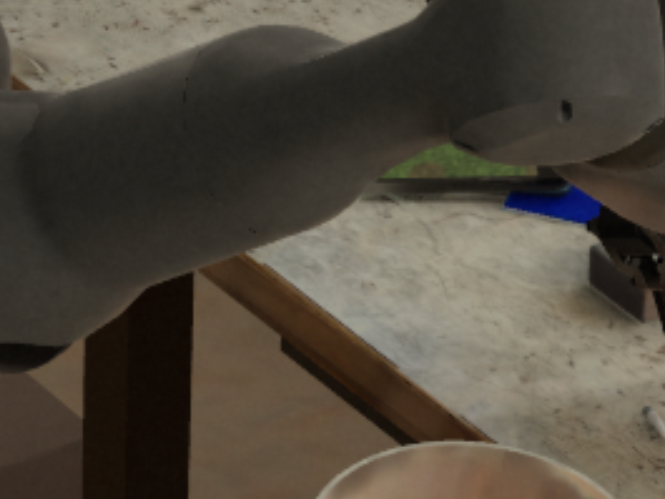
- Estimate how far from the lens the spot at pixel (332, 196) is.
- 8.1 ft or so.
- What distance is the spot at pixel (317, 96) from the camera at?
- Roughly 8.0 ft from the viewpoint.
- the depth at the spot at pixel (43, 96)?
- That's 8.4 ft.
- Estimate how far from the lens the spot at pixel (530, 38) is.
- Close to 7.7 ft.
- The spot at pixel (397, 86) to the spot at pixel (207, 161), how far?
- Approximately 0.4 ft.
